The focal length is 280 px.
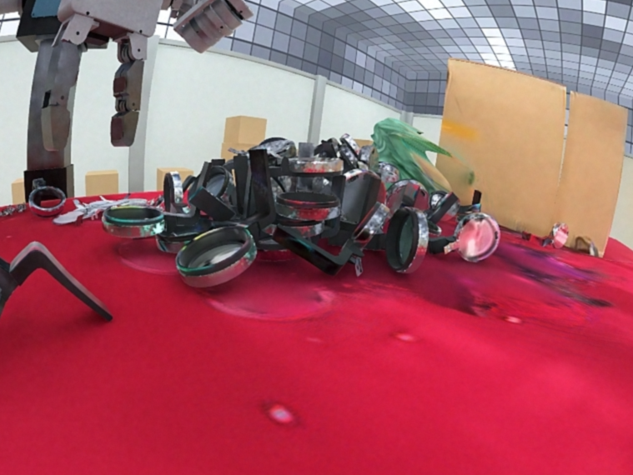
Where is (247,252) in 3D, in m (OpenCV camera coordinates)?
(-0.052, 0.011, 0.210)

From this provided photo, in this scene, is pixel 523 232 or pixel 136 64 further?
pixel 523 232

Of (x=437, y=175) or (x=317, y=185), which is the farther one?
(x=437, y=175)

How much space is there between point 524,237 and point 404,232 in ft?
1.606

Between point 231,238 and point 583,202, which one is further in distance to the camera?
point 583,202

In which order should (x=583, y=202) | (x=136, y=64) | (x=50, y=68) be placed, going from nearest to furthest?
(x=50, y=68), (x=136, y=64), (x=583, y=202)

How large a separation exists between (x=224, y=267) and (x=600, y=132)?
3.089 feet

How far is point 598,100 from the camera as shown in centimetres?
44.3

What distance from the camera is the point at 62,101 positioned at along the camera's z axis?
0.203m

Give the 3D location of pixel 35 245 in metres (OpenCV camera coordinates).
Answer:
(-0.154, 0.004, 0.102)

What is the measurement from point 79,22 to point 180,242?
30.0cm

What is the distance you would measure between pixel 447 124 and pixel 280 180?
0.601 m

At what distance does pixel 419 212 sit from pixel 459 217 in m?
0.412

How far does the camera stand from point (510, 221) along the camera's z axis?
2.214 feet

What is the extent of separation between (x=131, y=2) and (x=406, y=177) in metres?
0.674

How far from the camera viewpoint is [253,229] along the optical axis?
24.4cm

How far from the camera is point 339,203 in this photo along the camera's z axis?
28.1cm

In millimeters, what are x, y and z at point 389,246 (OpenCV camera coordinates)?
(81, 10, 309)

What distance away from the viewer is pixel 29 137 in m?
0.447

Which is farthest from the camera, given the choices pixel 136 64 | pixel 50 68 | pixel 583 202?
pixel 583 202

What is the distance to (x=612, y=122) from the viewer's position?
0.428m

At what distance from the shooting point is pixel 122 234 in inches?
8.53

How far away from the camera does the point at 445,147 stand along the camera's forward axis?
722mm
